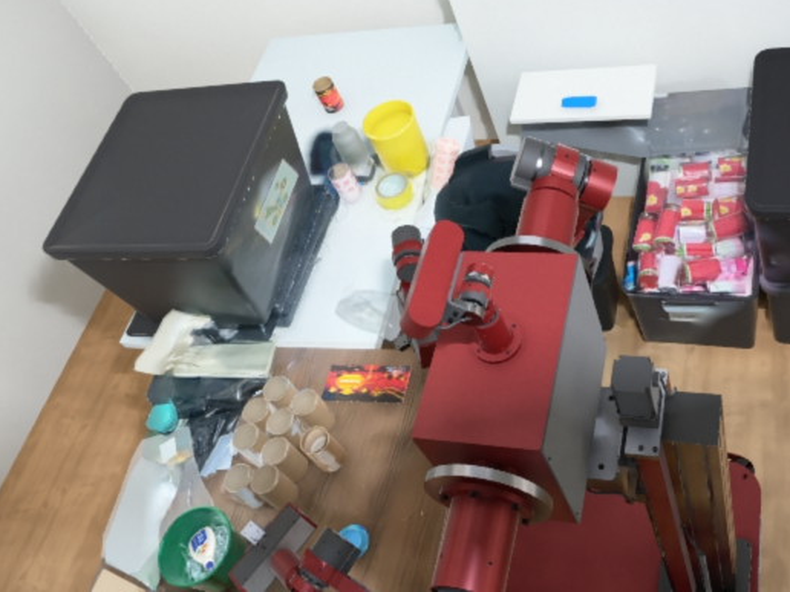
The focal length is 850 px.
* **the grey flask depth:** 2.25m
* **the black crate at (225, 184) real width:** 0.53m
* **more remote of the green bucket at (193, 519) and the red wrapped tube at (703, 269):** The red wrapped tube
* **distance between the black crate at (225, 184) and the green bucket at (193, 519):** 0.71m
